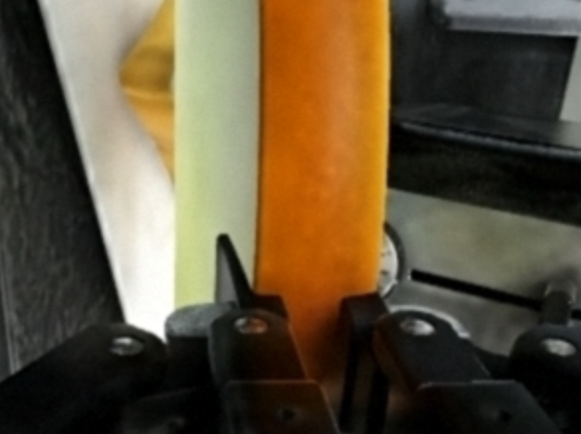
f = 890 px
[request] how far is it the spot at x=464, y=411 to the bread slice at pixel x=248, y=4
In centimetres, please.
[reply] approximately 7.7cm
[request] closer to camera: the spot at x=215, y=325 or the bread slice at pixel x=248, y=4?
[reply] the spot at x=215, y=325
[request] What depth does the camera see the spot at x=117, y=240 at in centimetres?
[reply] approximately 29.2cm
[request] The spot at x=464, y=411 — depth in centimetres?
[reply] approximately 10.5cm
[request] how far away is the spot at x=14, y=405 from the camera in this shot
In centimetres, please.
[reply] approximately 10.3cm
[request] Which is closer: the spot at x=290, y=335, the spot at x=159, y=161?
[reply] the spot at x=290, y=335
